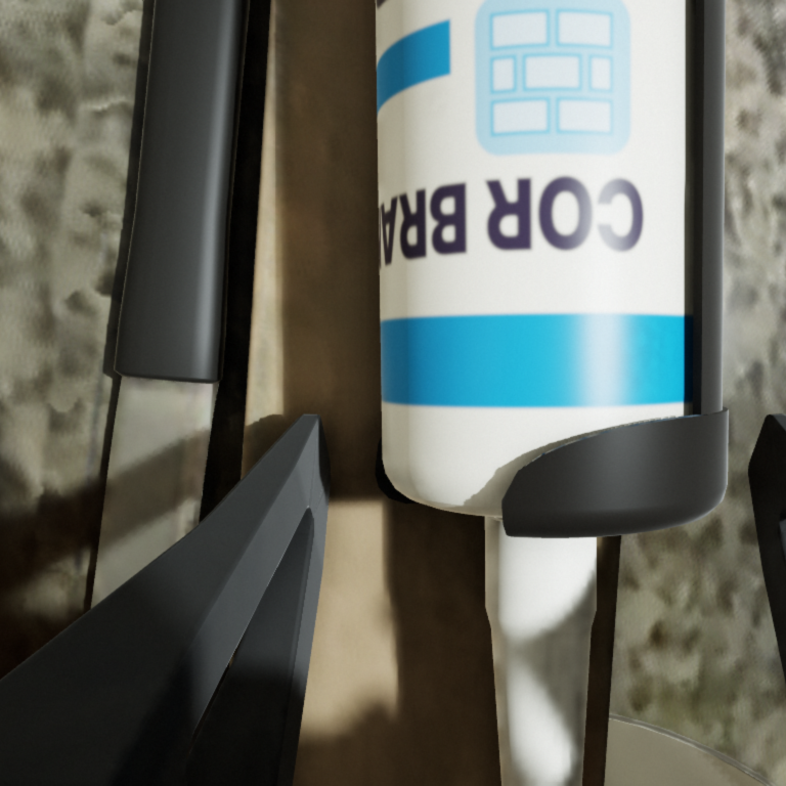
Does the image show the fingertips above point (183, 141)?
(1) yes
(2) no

(2) no

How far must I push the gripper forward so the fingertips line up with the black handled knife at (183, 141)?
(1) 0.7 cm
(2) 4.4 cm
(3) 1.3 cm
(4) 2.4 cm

(2) 4.4 cm

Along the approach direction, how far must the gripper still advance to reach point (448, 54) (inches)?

0.4 in.

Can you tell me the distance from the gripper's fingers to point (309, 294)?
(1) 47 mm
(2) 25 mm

(1) 47 mm

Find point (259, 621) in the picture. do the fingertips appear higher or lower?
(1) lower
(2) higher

(2) higher

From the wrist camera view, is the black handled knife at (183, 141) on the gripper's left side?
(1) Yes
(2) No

(1) Yes

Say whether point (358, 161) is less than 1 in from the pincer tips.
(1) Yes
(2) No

(2) No

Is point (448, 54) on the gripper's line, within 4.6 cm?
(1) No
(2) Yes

(1) No

